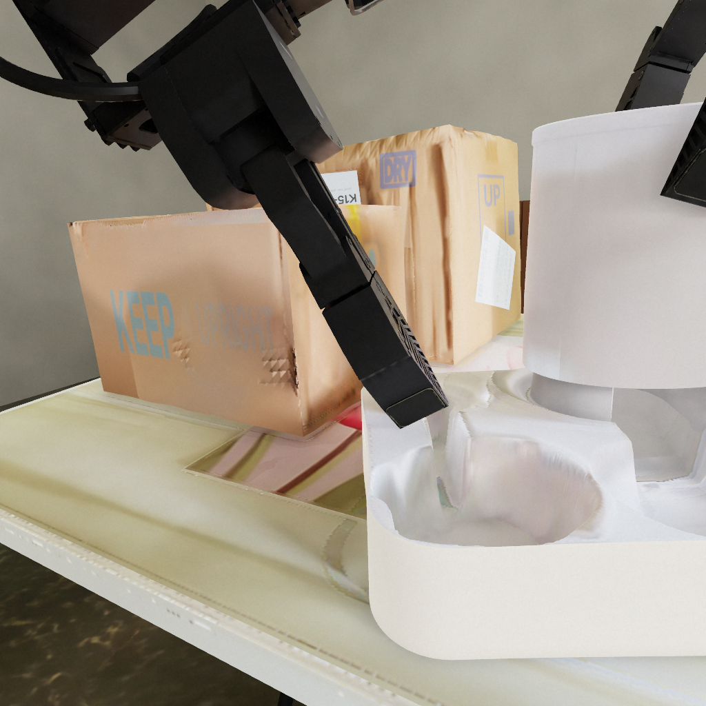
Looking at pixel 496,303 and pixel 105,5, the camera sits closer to pixel 105,5.
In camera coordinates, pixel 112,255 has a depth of 16.0 in.
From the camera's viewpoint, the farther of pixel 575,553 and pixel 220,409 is pixel 220,409.
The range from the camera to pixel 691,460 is 10.4 in.
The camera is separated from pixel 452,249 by 18.3 in.
